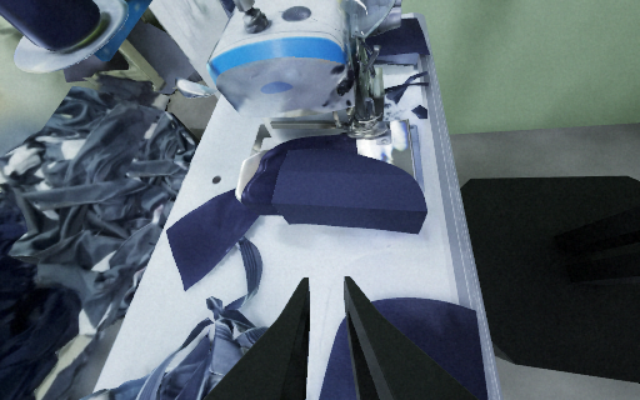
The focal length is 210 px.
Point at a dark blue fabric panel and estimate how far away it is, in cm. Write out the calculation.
Pixel: (316, 190)
Edges: (276, 184), (423, 195)
Size in the image = √((423 − 276)² + (195 − 184)²) = 147 px
Real size ≈ 15.9 cm
Depth = focal length × real size ÷ size in the image = 210 × 15.9 ÷ 147 = 22.7 cm
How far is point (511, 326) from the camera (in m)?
0.618
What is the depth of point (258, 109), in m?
0.209
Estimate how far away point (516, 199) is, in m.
0.768
